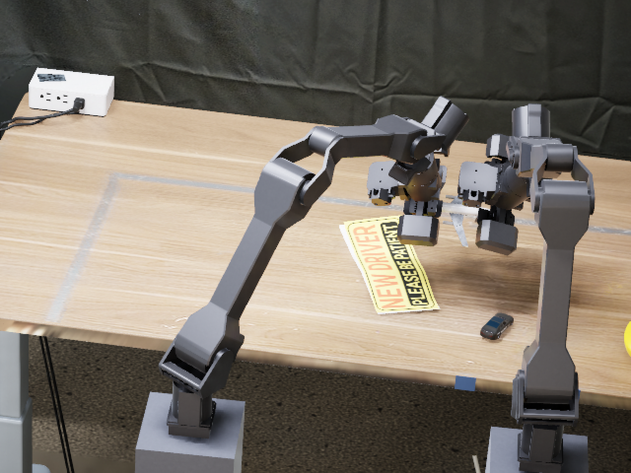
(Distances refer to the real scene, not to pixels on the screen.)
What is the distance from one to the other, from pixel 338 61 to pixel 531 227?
47.4cm

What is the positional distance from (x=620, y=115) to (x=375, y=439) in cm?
102.5

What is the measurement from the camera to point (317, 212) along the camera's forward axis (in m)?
3.773

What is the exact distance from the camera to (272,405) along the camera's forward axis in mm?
4758

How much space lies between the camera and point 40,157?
3.871m

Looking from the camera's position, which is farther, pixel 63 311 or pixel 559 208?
pixel 63 311

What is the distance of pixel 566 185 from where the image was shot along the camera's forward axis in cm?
309.5

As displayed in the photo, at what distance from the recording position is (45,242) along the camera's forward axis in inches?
143.18

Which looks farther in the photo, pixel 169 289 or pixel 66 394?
pixel 66 394

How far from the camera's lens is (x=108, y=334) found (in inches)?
135.31

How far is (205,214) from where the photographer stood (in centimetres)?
374.4

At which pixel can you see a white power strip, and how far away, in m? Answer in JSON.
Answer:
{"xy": [57, 99], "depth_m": 3.996}

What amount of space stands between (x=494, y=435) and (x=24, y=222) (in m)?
0.897

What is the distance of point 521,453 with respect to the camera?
319.9 cm

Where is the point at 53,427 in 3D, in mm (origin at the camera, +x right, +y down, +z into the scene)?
(-537, 391, 4644)

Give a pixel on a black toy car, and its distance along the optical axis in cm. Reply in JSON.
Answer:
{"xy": [496, 323], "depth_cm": 348.2}

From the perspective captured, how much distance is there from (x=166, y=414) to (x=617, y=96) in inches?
45.07

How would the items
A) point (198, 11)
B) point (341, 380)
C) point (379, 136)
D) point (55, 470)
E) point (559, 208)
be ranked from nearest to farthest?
1. point (559, 208)
2. point (379, 136)
3. point (198, 11)
4. point (55, 470)
5. point (341, 380)

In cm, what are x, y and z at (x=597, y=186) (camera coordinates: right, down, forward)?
(48.8, -8.6, 390.7)
